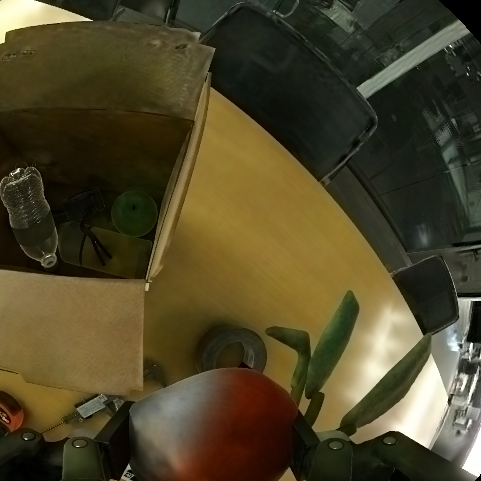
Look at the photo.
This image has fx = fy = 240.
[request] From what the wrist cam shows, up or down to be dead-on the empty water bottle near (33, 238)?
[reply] up
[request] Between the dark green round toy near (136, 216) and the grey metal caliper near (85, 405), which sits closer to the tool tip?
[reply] dark green round toy
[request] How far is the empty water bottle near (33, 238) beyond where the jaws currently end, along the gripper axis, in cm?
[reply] 13.6
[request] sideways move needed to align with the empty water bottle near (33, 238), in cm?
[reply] 24.0 to the left
